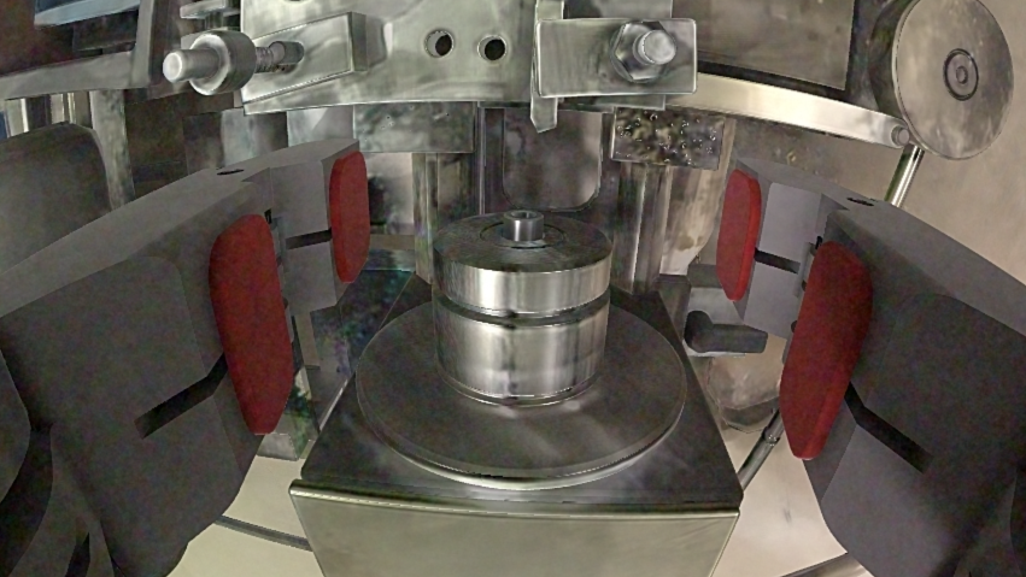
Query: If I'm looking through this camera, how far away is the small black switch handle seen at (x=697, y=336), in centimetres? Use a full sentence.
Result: The small black switch handle seen at (x=697, y=336) sits 48.6 centimetres from the camera.
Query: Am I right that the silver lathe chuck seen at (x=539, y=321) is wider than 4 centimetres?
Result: yes
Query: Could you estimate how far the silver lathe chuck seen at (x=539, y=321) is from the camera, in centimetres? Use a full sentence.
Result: Seen from the camera, the silver lathe chuck seen at (x=539, y=321) lies at a depth of 17.5 centimetres.
